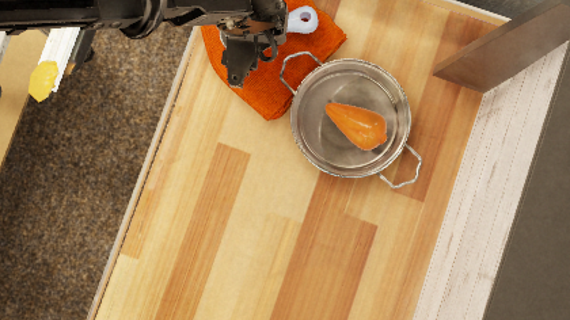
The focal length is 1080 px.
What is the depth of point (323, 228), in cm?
90.0
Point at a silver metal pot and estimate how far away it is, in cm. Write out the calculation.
Pixel: (315, 140)
Edge pixels: (291, 133), (408, 105)
Size in the image = sqrt((408 - 291)^2 + (133 - 105)^2) = 120 px
Physical size ≈ 9.8 cm
Distance from the camera = focal length * physical size / size in the image = 1080 * 9.8 / 120 = 88.2 cm
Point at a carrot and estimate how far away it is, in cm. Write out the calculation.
Pixel: (365, 121)
Edge pixels: (342, 104), (381, 143)
Size in the image = sqrt((381 - 342)^2 + (143 - 104)^2) = 55 px
Physical size ≈ 4.5 cm
Distance from the camera = focal length * physical size / size in the image = 1080 * 4.5 / 55 = 88.4 cm
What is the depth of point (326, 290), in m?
0.89
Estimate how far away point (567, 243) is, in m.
0.54
